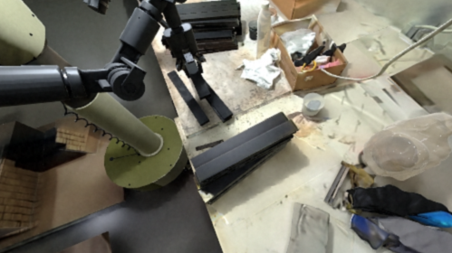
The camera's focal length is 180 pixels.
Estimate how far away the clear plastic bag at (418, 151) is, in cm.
57.3
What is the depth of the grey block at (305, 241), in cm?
56.0
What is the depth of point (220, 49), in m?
1.026
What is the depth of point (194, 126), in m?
0.829
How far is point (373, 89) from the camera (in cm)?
86.9
